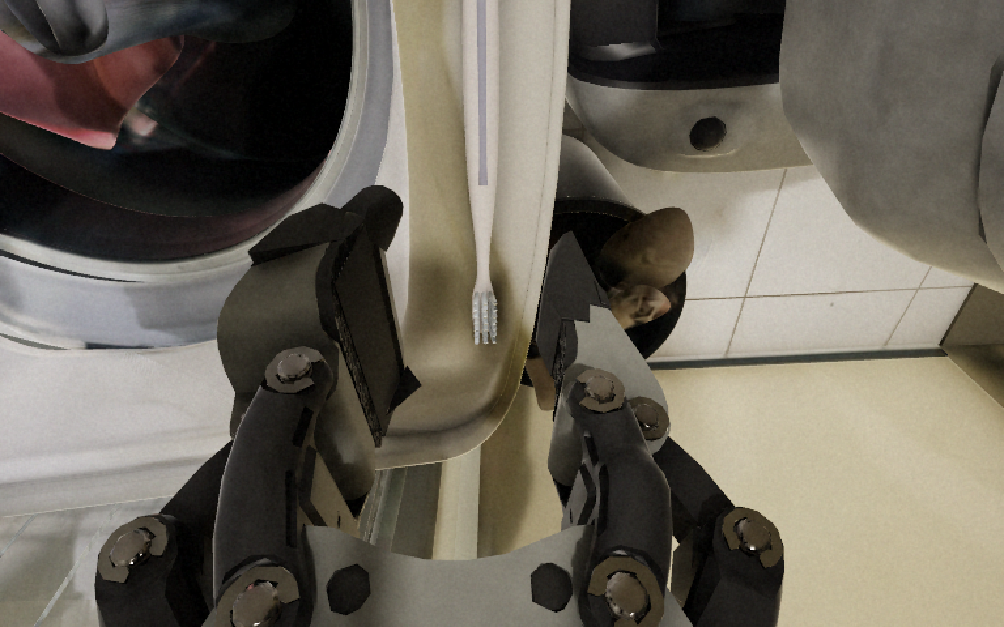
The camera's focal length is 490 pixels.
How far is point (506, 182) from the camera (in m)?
0.218
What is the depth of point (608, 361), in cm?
9.9
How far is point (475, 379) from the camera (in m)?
0.291
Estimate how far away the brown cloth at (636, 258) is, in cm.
69.7
